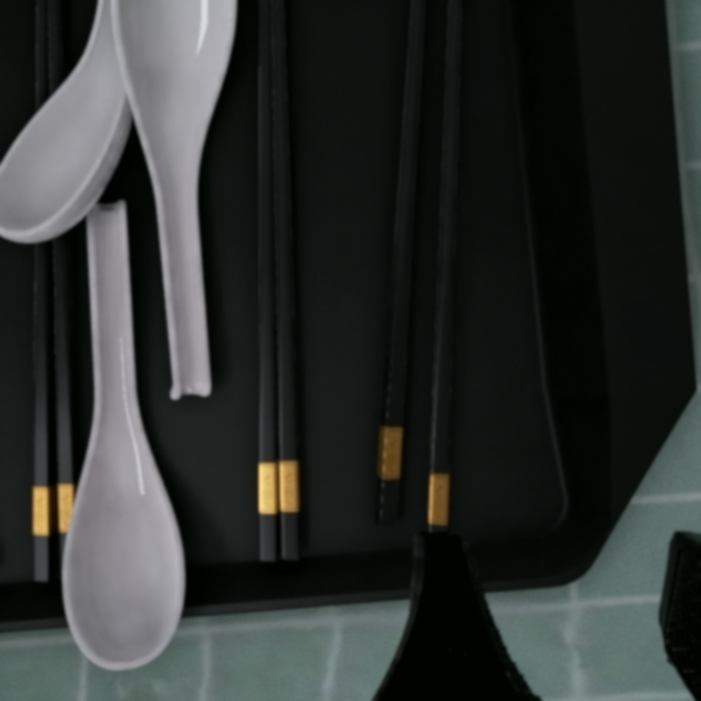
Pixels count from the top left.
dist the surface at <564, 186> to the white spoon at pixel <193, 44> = 133 mm
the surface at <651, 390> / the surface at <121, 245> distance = 179 mm
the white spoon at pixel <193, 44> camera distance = 225 mm
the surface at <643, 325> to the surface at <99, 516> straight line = 194 mm
